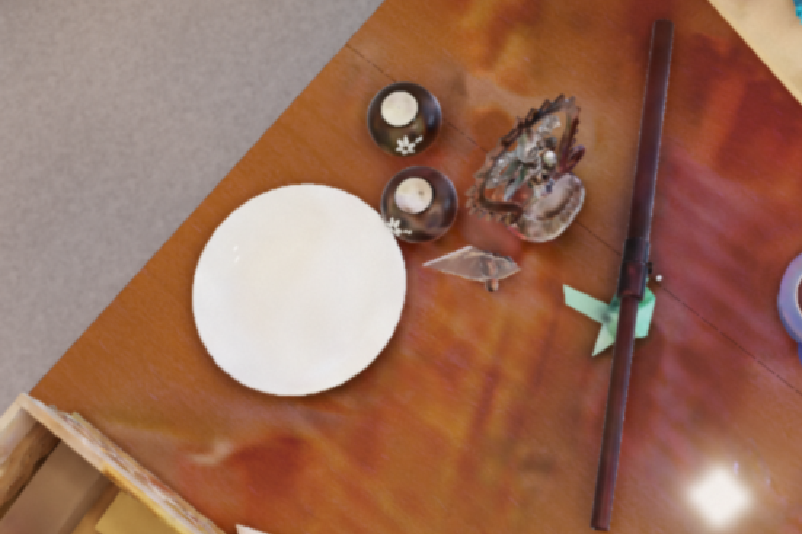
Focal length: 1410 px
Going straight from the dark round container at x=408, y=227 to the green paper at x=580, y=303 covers 0.19 m.
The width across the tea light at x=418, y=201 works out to 0.04 m.
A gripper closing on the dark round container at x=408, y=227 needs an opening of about 0.08 m.
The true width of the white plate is 0.22 m.
